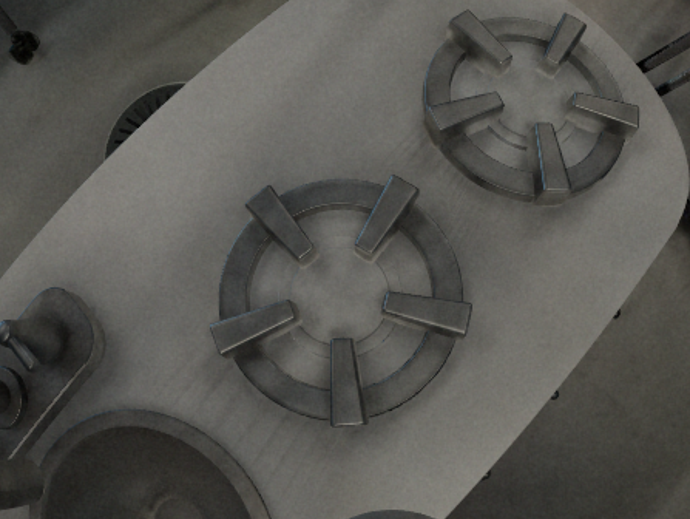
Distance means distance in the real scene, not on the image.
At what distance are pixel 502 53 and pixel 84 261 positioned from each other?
28.9 cm

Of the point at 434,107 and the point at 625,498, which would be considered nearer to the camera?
the point at 434,107

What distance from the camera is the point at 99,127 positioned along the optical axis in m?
0.84

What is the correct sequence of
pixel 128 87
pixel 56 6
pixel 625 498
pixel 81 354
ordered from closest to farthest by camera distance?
pixel 81 354, pixel 625 498, pixel 128 87, pixel 56 6

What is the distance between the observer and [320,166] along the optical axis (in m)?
0.32

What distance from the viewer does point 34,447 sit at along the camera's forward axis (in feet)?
0.93

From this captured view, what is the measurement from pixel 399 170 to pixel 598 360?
21.71 inches

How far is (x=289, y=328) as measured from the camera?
0.935 ft

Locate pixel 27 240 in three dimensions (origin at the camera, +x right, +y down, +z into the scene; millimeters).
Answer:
(-537, -35, 800)

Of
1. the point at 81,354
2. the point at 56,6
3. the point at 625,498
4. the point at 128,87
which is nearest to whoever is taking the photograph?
the point at 81,354

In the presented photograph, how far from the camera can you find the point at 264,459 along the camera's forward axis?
0.910 ft

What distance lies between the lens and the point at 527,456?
0.68 metres

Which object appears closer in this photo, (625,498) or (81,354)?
(81,354)

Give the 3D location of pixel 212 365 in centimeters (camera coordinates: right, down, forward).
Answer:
(-7.5, 5.8, 29.1)

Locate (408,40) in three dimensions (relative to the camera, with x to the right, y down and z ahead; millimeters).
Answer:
(40, -146, 336)

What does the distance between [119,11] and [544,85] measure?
895mm

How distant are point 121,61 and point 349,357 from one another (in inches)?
33.00

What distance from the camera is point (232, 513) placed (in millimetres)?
313

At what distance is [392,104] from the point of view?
0.33 metres

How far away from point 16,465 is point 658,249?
1.176ft

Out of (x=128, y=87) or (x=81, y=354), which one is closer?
(x=81, y=354)

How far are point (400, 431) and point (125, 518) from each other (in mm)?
207

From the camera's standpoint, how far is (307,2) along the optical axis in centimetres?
34.9
